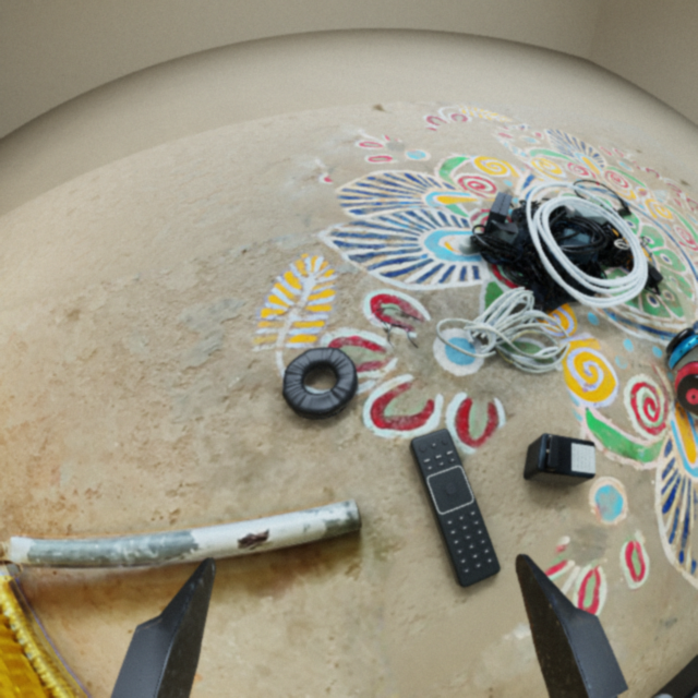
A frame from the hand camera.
[request] If I'm looking through this camera, how far away is the long cylinder near column 108, row 548 (cm)?
[reply] Its depth is about 26 cm.
[request] Find the distance between the black adapter near column 549, row 453 and the camera. Report lengths in cm.
[reply] It's roughly 31 cm from the lens.
[request] farther from camera: the white cable coil near column 640, row 264 or the black remote near column 445, row 466?
[reply] The white cable coil is more distant.
[request] the depth at point column 447, row 489 (cm)?
[reply] About 32 cm.
[request] Where along the depth axis is point column 449, row 476, counting from the camera (cm)?
[reply] I'd estimate 33 cm.
[request] Work out how far the black adapter near column 549, row 453 is from point column 548, row 350. Report lengths in cm.
[reply] I get 15 cm.
